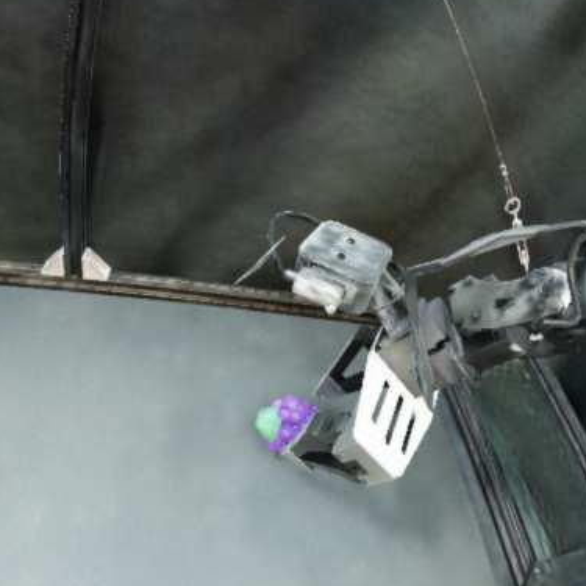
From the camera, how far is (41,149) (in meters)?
0.411

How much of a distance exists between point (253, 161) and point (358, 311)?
242 millimetres

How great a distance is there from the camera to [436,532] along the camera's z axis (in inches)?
13.08

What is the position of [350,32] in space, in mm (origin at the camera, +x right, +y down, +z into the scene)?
(48, -238, 356)

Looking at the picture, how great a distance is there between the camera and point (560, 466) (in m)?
0.429

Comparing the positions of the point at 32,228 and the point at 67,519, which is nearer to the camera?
the point at 67,519

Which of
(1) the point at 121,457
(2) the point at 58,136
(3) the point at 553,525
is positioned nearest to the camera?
(1) the point at 121,457

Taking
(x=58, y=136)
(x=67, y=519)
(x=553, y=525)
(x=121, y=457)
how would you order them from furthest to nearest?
1. (x=58, y=136)
2. (x=553, y=525)
3. (x=121, y=457)
4. (x=67, y=519)

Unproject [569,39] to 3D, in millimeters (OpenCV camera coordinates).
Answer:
(280, -279, 356)

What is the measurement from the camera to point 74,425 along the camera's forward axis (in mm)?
330

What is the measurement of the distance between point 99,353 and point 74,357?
0.025 m

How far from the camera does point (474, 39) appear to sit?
1.172ft

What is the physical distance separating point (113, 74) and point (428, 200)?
35.5 centimetres

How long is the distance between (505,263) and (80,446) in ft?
1.723

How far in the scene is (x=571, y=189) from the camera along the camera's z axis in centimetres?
47.0

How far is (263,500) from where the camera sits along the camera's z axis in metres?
0.323

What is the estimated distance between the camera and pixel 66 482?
0.950ft

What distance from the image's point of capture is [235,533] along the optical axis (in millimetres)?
295

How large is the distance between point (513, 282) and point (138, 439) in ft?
0.988

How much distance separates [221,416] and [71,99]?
0.311 metres

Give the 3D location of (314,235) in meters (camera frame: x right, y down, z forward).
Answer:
(0.013, -0.034, 0.263)

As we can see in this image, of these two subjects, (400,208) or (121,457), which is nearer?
(121,457)

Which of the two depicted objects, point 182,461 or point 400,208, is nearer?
point 182,461
